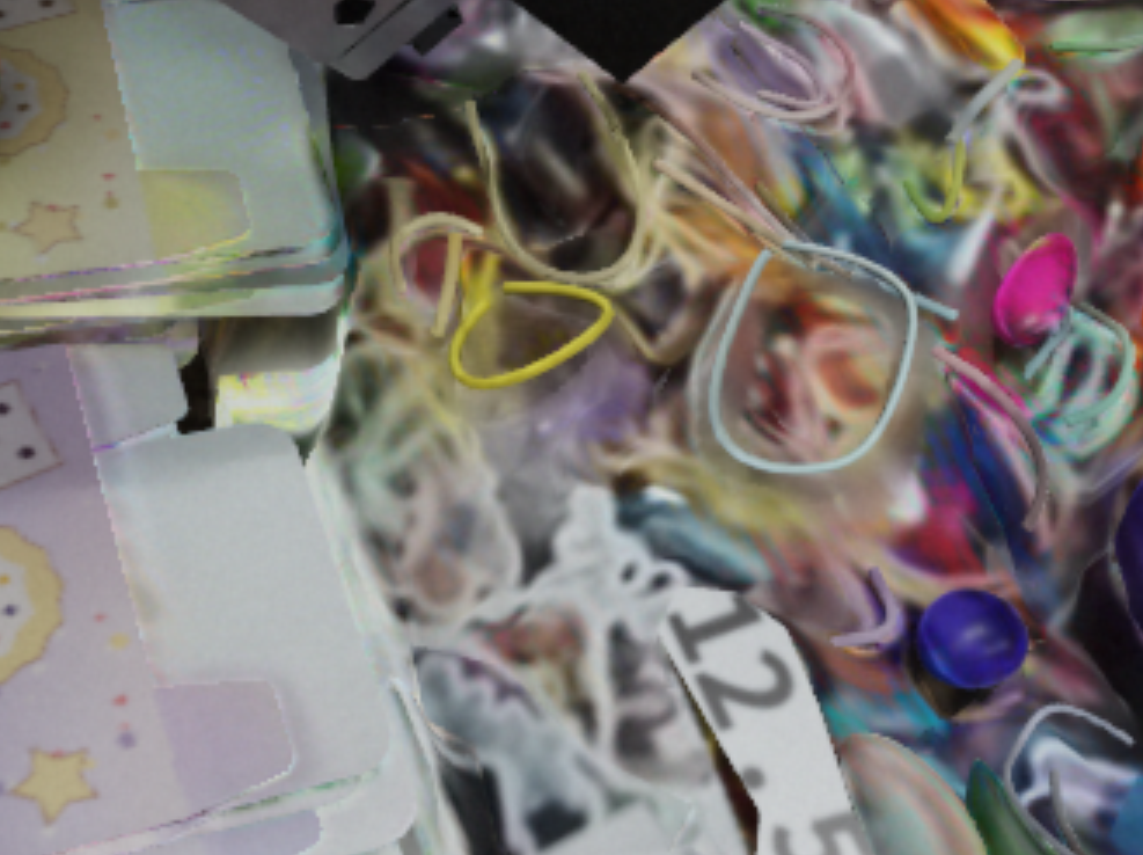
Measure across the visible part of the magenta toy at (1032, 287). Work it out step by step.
Actual size: about 1.4 cm
Opposite edges: (1006, 274), (1069, 306)
Size in pixels = sqrt((1069 - 1006)^2 + (306 - 274)^2) = 71 px
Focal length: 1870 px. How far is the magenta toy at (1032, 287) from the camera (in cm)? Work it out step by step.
Distance from the camera = focal length * actual size / size in pixels = 1870 * 1.4 / 71 = 36.9 cm
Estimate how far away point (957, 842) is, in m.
0.30
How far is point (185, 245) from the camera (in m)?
0.32
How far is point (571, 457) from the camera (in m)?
0.32
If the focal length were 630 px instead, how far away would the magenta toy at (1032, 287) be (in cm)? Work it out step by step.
Distance from the camera = focal length * actual size / size in pixels = 630 * 1.4 / 71 = 12.4 cm
